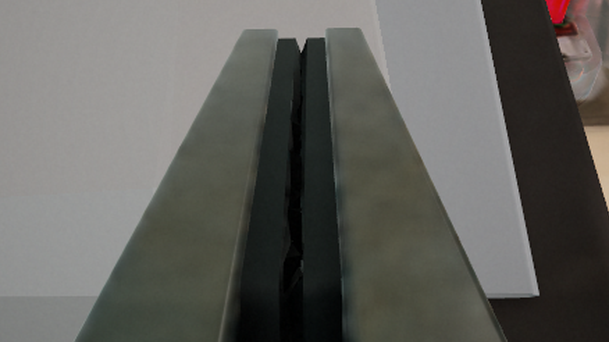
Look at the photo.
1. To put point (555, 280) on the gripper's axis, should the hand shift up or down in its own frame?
Down.
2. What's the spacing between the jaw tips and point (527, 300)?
4.7 centimetres.
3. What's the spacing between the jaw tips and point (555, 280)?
5.0 centimetres.
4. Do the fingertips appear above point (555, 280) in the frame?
Yes.
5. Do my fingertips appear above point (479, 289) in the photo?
Yes.
